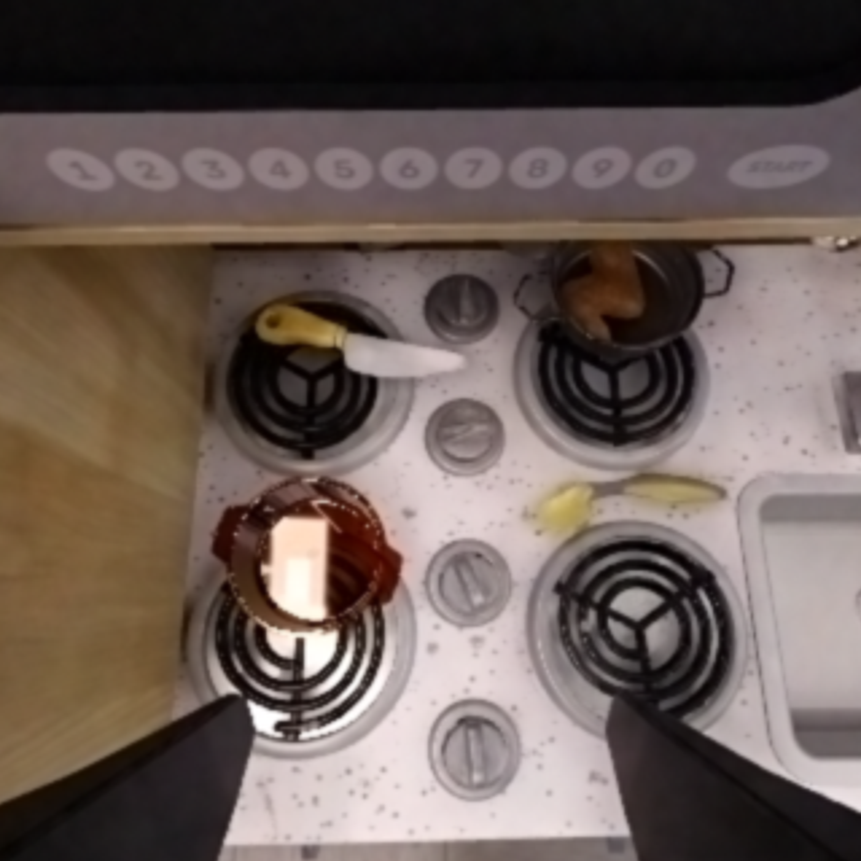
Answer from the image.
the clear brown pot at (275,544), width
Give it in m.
0.087 m

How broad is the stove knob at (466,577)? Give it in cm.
3.6 cm

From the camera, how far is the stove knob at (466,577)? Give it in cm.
35.8 cm

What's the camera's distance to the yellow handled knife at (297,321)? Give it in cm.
38.9 cm

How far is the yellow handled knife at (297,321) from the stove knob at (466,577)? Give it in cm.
19.5 cm

